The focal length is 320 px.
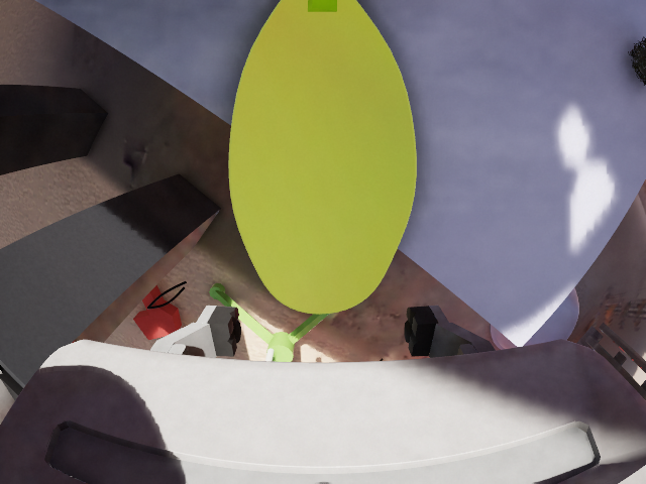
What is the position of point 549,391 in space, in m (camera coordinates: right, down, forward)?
(0.066, 0.044, 0.068)

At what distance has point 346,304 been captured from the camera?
0.553 feet

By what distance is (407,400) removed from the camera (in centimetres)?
7.4

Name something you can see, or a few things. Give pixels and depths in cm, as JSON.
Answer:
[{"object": "loose green fan blade", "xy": [326, 226], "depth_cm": 15.4}]

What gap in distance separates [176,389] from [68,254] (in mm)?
353

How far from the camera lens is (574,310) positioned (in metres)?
0.724

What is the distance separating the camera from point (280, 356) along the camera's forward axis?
0.724 meters

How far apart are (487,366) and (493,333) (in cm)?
95.9

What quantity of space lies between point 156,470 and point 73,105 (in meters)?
0.830

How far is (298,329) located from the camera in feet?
2.499

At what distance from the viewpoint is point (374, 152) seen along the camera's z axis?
0.139 m

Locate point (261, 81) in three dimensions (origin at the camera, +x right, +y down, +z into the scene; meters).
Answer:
(-0.027, -0.071, 0.126)

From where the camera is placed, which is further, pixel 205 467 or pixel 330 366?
pixel 330 366

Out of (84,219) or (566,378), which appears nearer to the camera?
(566,378)

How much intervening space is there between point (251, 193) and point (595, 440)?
159 mm

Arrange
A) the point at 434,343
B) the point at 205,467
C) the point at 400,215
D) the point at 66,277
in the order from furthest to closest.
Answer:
1. the point at 66,277
2. the point at 400,215
3. the point at 434,343
4. the point at 205,467

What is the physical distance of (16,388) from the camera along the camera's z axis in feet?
0.513

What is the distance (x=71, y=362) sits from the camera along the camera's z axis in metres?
0.077
